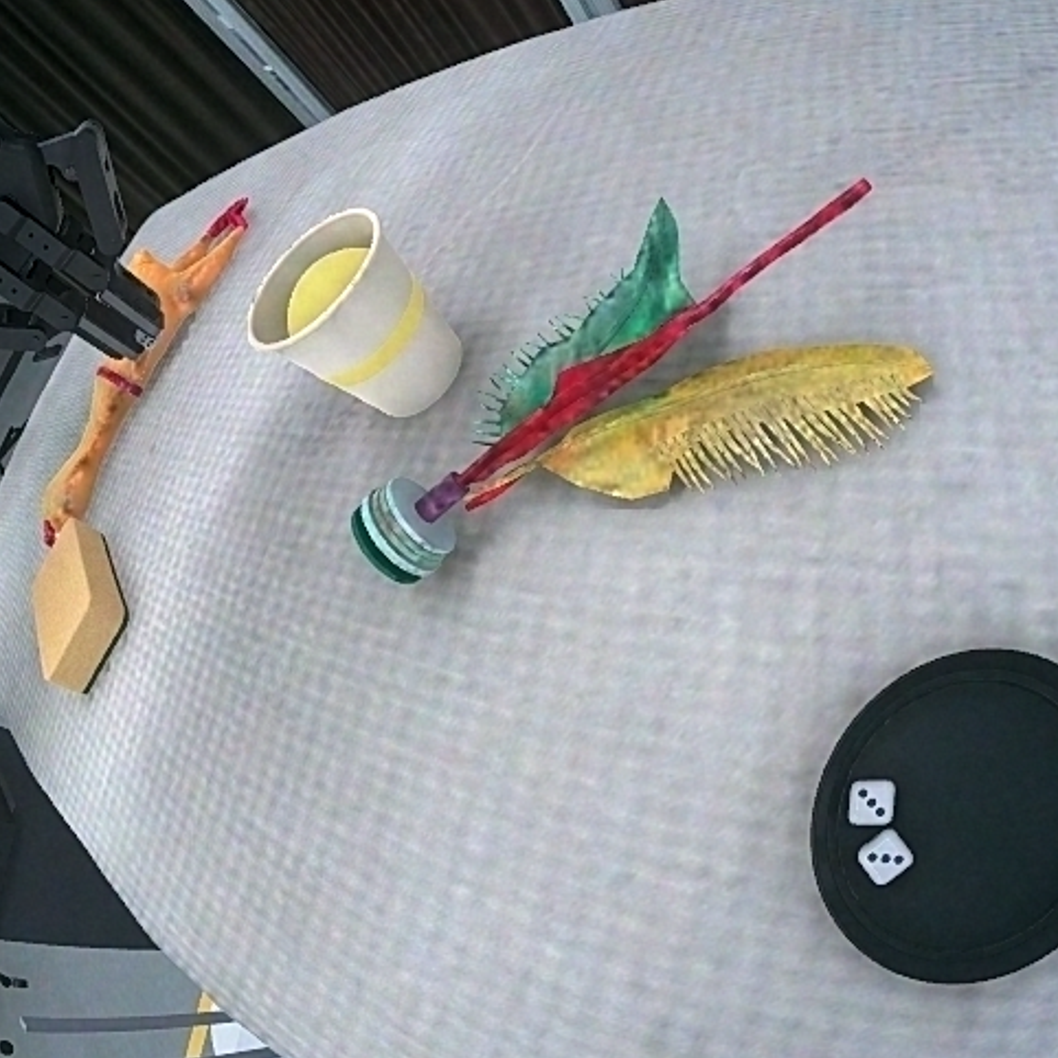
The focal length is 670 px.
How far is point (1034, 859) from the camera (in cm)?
11.2
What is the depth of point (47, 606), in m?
0.35
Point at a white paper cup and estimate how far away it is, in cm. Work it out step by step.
Location: (385, 277)
Opposite edges: (278, 353), (388, 243)
Span in pixels = √((388 - 278)² + (353 - 243)²) = 156 px
Actual span ≈ 6.0 cm
Distance = focal length · actual span / span in pixels = 670 · 6.0 / 156 = 25.8 cm
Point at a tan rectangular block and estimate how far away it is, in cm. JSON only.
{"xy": [88, 595], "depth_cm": 32.3}
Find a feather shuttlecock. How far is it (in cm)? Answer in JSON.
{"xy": [639, 455], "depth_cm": 21.9}
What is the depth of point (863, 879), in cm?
13.3
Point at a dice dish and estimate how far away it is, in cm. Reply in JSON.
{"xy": [999, 817], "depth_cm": 12.2}
